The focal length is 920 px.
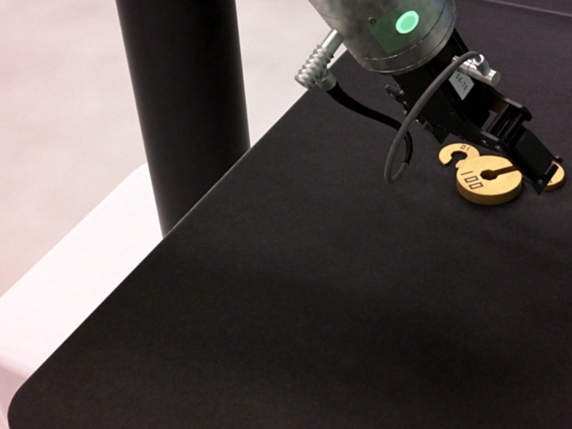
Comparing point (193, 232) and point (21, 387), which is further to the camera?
point (193, 232)

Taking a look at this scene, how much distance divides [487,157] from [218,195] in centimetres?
19.4

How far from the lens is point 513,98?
2.355ft

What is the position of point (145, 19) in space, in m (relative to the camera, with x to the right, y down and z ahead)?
(-0.146, -0.203, 0.955)

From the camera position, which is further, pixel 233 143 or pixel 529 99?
pixel 233 143

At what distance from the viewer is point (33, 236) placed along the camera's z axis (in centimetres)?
183.6

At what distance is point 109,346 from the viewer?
1.840 ft

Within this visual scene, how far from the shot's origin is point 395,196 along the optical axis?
64.2cm

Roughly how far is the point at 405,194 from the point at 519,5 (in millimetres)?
283

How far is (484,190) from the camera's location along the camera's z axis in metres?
0.622

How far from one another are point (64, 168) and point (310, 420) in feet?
5.228

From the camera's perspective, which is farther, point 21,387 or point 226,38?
point 226,38

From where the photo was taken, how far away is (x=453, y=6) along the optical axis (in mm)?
444

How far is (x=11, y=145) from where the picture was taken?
82.44 inches

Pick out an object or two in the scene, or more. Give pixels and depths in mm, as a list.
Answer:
- slotted mass (499,183): 626 mm

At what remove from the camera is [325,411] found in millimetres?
507

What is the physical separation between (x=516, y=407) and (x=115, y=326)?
0.807ft

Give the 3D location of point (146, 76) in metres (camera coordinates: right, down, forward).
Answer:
(-0.154, -0.151, 1.008)
